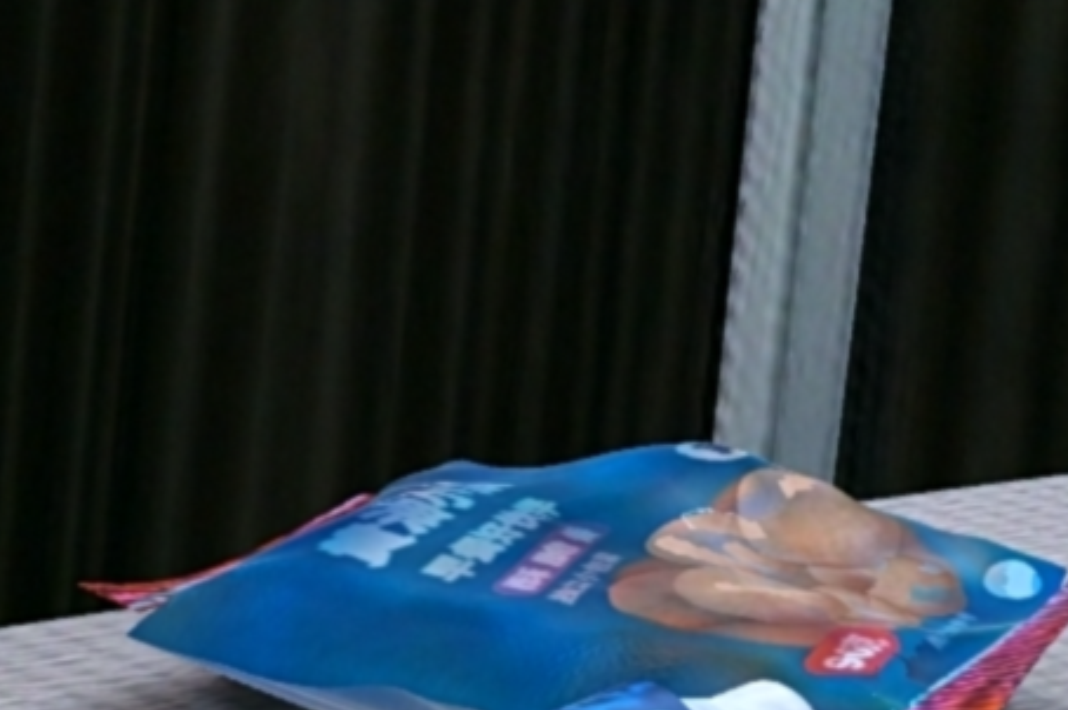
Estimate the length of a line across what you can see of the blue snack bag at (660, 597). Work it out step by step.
Real size ≈ 16.4 cm
Edges: (235, 558), (1060, 634)
Size in the image = √((1060 − 235)² + (634 − 558)²) = 828 px
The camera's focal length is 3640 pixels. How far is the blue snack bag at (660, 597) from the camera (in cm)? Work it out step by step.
Distance = focal length × real size ÷ size in the image = 3640 × 16.4 ÷ 828 = 72.1 cm
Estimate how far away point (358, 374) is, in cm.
132.2
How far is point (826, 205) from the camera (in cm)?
143.8
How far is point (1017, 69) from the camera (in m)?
1.41
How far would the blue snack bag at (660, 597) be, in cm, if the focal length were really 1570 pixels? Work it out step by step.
Distance = focal length × real size ÷ size in the image = 1570 × 16.4 ÷ 828 = 31.1 cm
